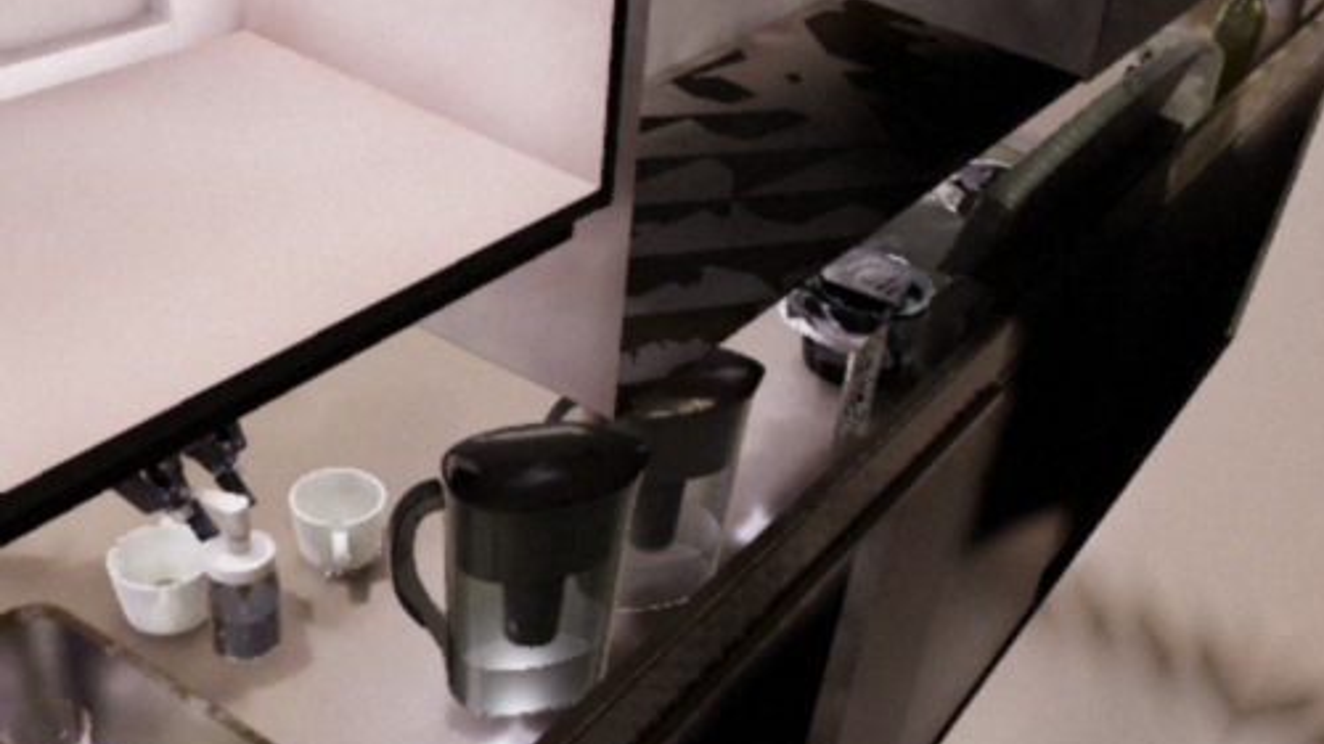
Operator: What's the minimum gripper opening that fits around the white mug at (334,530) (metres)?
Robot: 0.08 m
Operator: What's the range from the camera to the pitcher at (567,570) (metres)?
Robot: 1.24 m
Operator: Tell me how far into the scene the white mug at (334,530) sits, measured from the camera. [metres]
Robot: 1.39 m
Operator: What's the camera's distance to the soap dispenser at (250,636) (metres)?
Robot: 1.30 m
